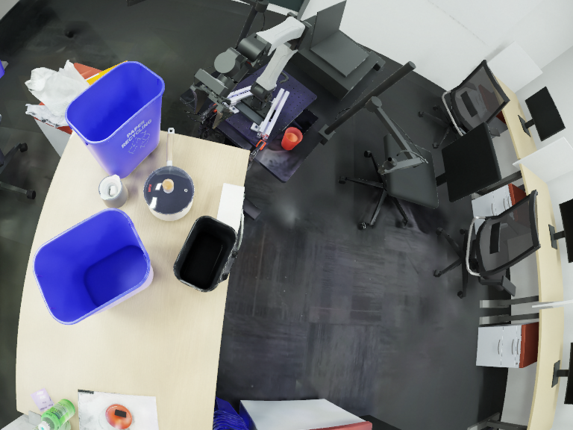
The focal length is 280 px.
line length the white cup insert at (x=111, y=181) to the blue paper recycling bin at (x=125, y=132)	0.221 m.
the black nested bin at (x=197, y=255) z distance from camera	0.861 m.
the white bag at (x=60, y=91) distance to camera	0.851 m.
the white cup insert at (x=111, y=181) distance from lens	0.816 m.
